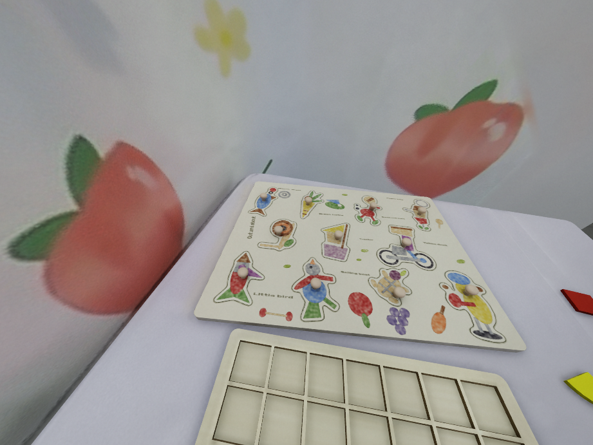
pixel x=481, y=388 z-depth:
14.6 cm
measured depth of pixel x=272, y=384:
13.3 cm
depth to the puzzle board @ x=436, y=321:
18.0 cm
pixel x=382, y=254 depth estimate:
23.3 cm
farther from camera (pixel x=405, y=259 vs pixel x=454, y=337):
pixel x=405, y=259
closer to viewer pixel x=405, y=211 vs pixel x=256, y=398:
pixel x=256, y=398
